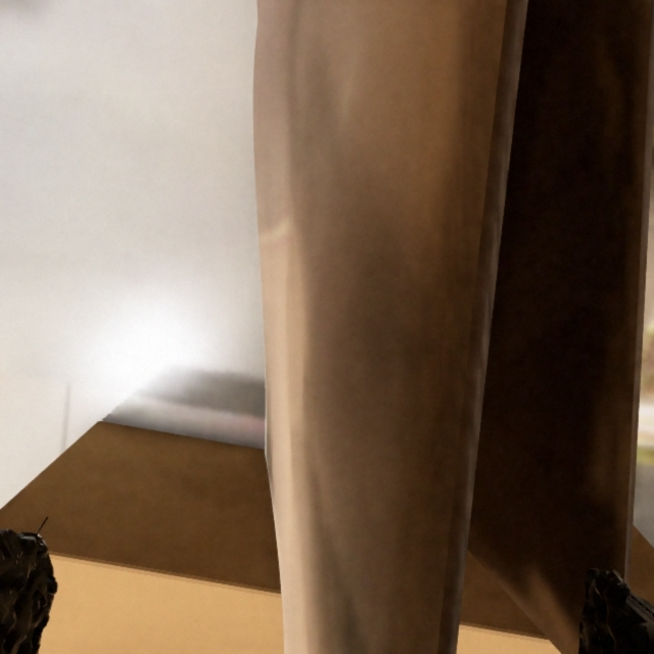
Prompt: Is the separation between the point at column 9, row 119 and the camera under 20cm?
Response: No.

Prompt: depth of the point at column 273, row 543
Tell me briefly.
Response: 27.8cm, roughly.

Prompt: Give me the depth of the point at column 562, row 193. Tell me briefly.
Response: Depth: 9.6cm.

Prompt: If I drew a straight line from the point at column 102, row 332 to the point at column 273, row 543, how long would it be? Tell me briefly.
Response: About 17.0cm apart.

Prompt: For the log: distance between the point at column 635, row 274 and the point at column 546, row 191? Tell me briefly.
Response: That's roughly 2.3cm.

